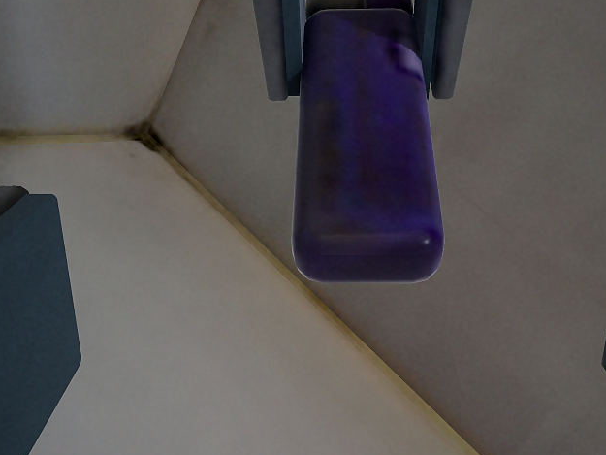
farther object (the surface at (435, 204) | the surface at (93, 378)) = surface at (93, 378)
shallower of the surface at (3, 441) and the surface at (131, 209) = surface at (3, 441)
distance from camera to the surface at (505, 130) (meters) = 0.390
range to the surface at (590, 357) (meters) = 0.381
